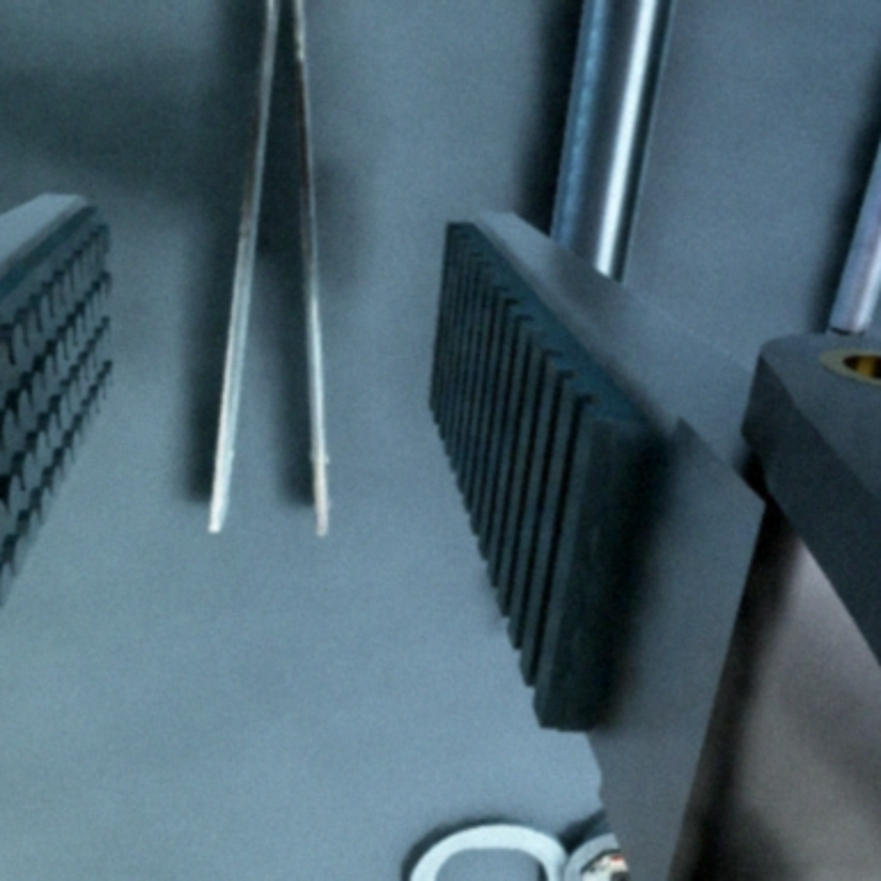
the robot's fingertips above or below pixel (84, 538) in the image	Above.
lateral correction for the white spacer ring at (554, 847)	Right.
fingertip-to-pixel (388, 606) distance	3 inches.
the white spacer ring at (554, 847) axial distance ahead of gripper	1 inch.
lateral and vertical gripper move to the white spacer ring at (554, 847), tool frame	Move the gripper 2 inches right and 4 inches down.
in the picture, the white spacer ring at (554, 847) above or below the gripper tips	Below.
